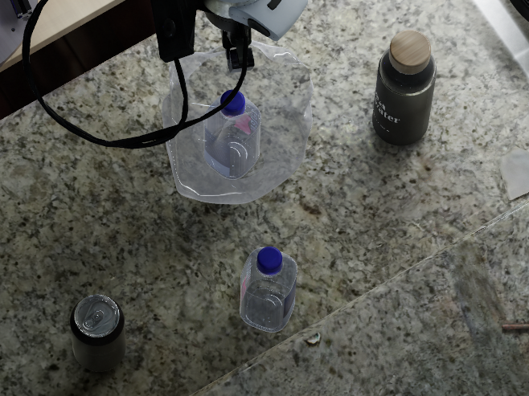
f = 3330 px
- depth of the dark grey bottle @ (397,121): 4.14 meters
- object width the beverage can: 0.07 meters
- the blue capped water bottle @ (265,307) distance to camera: 4.04 meters
